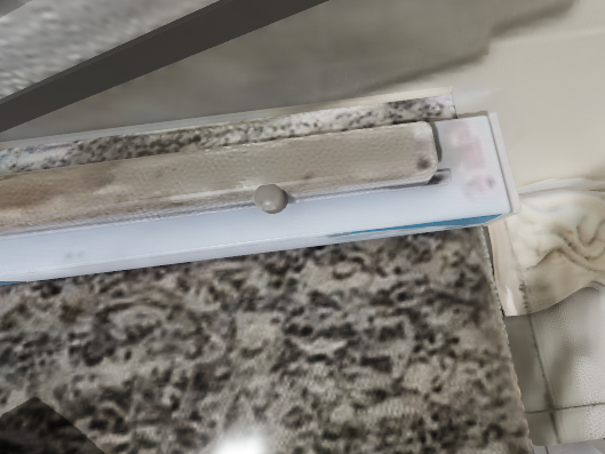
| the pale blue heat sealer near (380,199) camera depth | 104mm |
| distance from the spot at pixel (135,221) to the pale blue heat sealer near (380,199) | 100mm |
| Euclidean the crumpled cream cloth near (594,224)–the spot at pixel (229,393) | 454mm |
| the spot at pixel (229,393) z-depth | 130mm |
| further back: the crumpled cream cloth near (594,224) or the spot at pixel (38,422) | the crumpled cream cloth near (594,224) |
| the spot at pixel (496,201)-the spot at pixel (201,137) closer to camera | the spot at pixel (496,201) |
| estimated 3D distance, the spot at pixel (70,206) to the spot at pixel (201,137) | 72mm |
